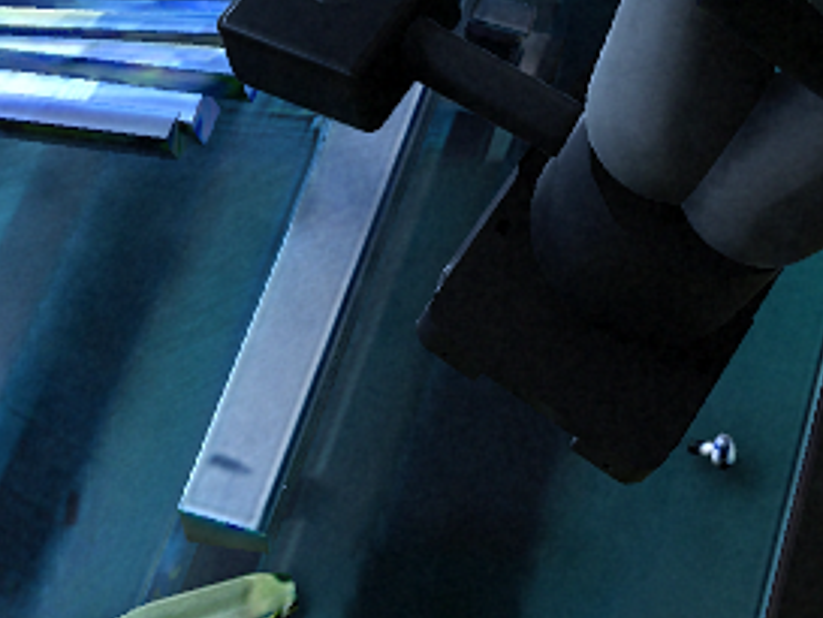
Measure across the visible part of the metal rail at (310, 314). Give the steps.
Real size: about 2.6 cm
Opposite edges: (262, 297), (352, 330)
Size in pixels = sqrt((352 - 262)^2 + (330 - 297)^2) = 96 px
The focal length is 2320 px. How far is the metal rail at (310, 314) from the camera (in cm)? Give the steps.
Distance from the camera = focal length * real size / size in pixels = 2320 * 2.6 / 96 = 62.8 cm
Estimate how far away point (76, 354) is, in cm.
70.1
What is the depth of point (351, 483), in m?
0.67
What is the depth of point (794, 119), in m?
0.48
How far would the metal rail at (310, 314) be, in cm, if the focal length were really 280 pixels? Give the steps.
Distance from the camera = focal length * real size / size in pixels = 280 * 2.6 / 96 = 7.6 cm
